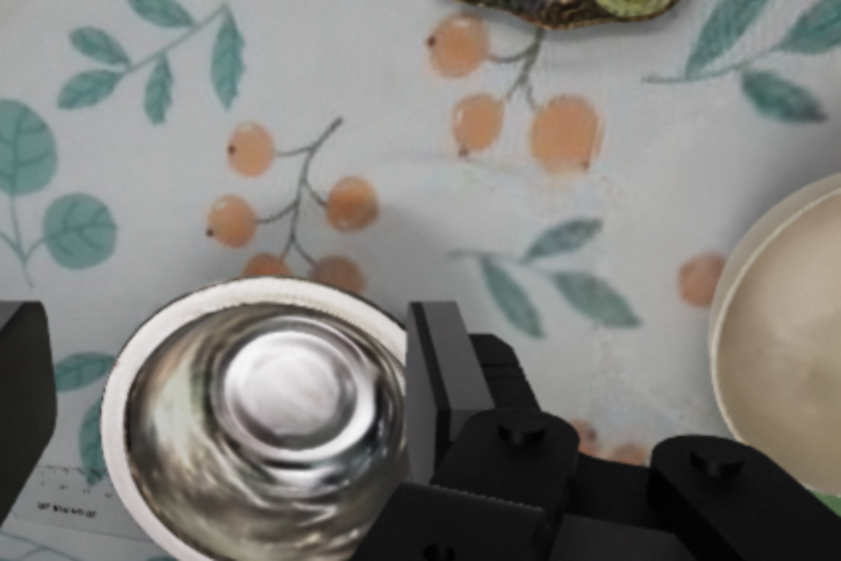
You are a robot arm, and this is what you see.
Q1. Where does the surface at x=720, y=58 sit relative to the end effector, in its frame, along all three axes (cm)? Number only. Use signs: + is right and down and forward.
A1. 14.9, -1.8, 21.3

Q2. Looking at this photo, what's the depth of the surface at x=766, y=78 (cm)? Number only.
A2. 33.4

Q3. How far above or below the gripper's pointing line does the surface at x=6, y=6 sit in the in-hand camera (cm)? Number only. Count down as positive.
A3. -3.4

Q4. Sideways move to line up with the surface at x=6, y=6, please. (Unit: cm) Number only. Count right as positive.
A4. -10.0

